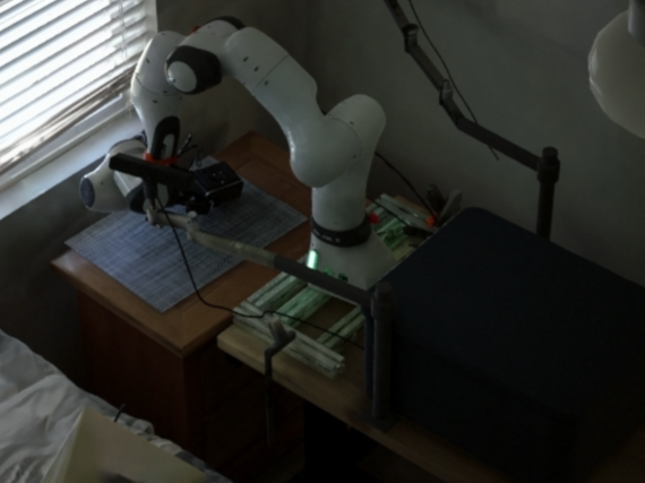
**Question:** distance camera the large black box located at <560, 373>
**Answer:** 4.06 m

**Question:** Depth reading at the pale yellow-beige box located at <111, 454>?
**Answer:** 3.83 m

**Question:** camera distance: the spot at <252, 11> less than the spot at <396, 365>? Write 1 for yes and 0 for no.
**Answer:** 0

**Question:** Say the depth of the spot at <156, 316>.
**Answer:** 4.73 m

